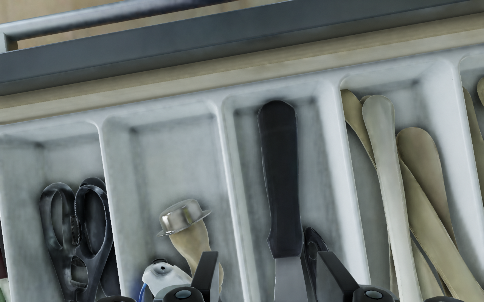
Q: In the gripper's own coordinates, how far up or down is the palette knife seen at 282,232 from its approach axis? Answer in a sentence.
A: The up/down move of the end effector in its own frame that lines it up with the palette knife seen at 282,232 is 1.8cm down.
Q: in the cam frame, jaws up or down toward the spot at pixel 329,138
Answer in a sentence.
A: From the wrist cam's viewpoint, getting the tool on the spot at pixel 329,138 means going up.
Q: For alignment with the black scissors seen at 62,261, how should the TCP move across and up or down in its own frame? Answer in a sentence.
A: To line the gripper up with the black scissors seen at 62,261 in its own frame, it should move 17.4cm to the left and 5.3cm down.
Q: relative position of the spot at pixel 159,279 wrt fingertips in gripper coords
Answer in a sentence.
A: Reaching the spot at pixel 159,279 means the fingers travel 7.8cm to the left, 5.5cm down and 11.0cm forward.
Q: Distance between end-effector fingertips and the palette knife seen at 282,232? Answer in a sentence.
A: The straight-line distance between the gripper tips and the palette knife seen at 282,232 is 11.7cm.
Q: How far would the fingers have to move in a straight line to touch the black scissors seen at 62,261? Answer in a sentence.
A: The black scissors seen at 62,261 sit 23.0cm from the gripper's fingertips.
